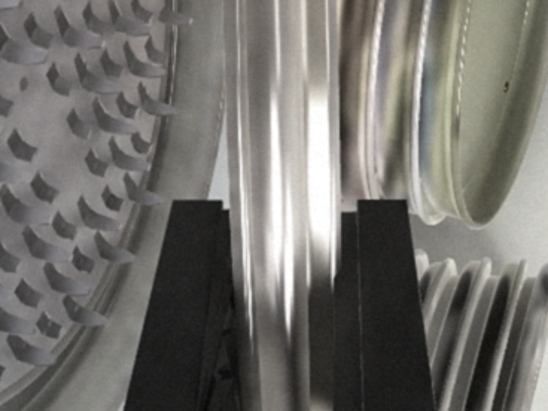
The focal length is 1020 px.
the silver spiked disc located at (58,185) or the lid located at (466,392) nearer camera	the silver spiked disc
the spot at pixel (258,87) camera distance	10.9 cm
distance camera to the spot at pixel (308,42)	11.5 cm
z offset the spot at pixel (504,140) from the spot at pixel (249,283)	28.3 cm
